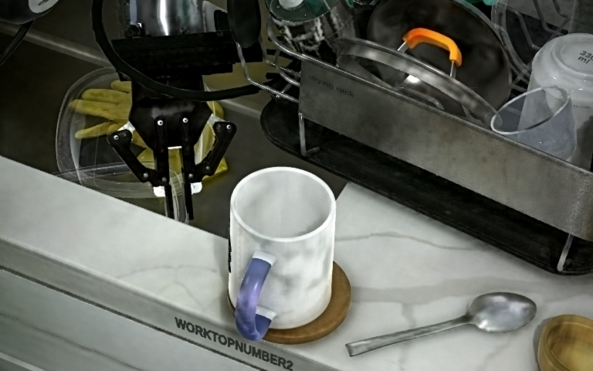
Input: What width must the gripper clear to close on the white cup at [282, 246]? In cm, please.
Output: 7.9 cm
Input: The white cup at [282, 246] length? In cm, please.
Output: 12.4 cm
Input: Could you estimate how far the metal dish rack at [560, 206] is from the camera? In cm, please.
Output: 105.2 cm
